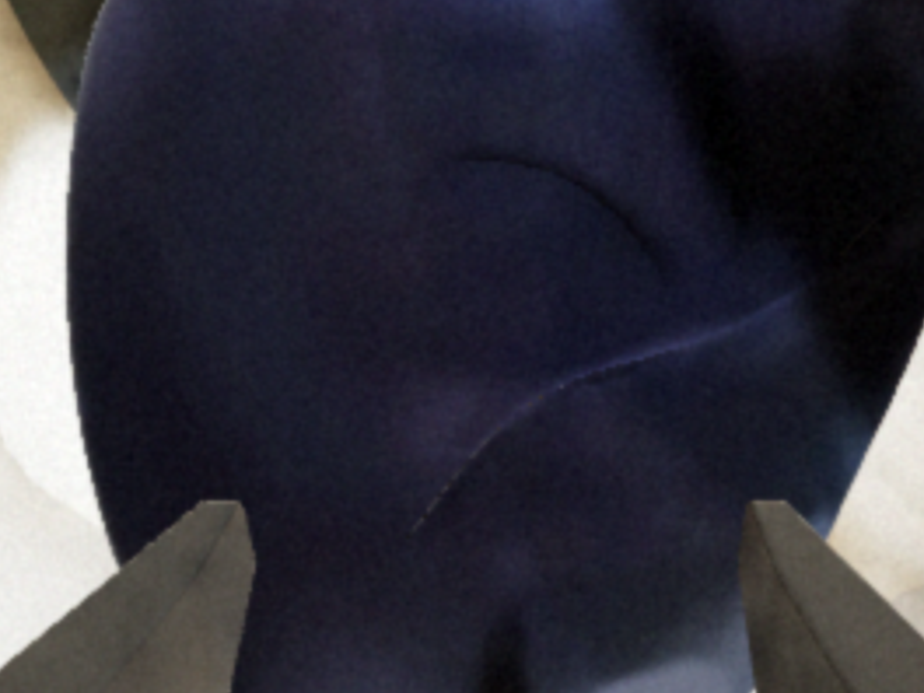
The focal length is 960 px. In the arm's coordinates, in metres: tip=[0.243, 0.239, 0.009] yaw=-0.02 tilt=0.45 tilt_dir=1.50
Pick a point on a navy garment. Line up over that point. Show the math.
Navy garment: at (386, 103)
Where the gripper would land: (507, 398)
Error right in the picture ≈ -0.027 m
Error up in the picture ≈ 0.064 m
Picture right, in the arm's axes = (cos(yaw), sin(yaw)) = (cos(-0.02), sin(-0.02)) = (1.000, -0.020)
Picture up, in the arm's axes = (-sin(yaw), cos(yaw)) = (0.020, 1.000)
Move = error right * picture right + error up * picture up = -0.027 * (1.000, -0.020) + 0.064 * (0.020, 1.000) = (-0.026, 0.065) m
Goal = tip + move = (0.243, 0.239) + (-0.026, 0.065) = (0.217, 0.304) m
Distance to move = sqrt((-0.026)^2 + 0.065^2) = 0.070 m
Lined up before moving (within 0.02 m)? 0.070 >= 0.02, so no
